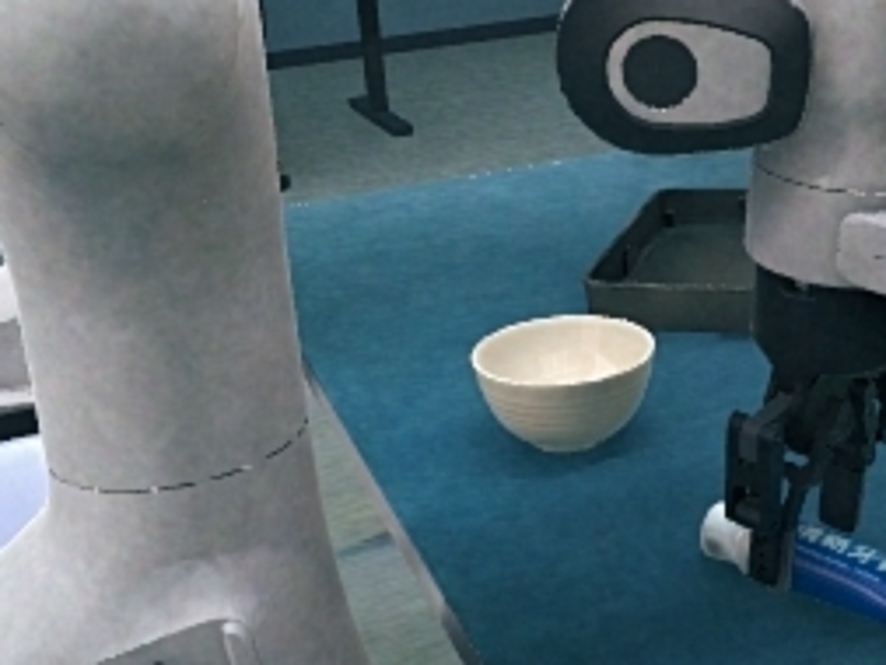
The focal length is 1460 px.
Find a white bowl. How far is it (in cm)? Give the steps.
Location: (569, 393)
Edges: (480, 383), (647, 383)
Apparent span = 647 − 480 = 167 px
Actual span ≈ 10.5 cm
Depth = focal length × actual span / apparent span = 1460 × 10.5 / 167 = 91.8 cm
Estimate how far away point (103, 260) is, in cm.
54.0
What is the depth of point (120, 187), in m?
0.510
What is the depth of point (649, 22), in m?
0.608
